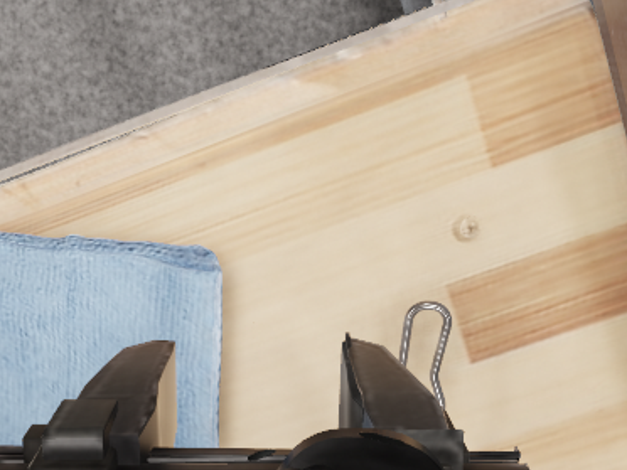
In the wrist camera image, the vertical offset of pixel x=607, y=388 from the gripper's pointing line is 0.034 m down.
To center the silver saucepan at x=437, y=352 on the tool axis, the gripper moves 0.053 m right and 0.011 m down.
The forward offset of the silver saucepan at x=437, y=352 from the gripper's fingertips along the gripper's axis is 0.050 m.
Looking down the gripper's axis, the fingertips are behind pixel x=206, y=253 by 0.075 m.
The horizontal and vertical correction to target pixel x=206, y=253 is 0.018 m left and 0.013 m up.
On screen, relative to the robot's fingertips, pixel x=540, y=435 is lower.
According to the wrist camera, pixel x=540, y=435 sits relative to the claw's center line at 0.052 m down.
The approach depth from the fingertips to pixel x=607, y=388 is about 0.076 m.
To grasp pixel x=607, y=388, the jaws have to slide right.
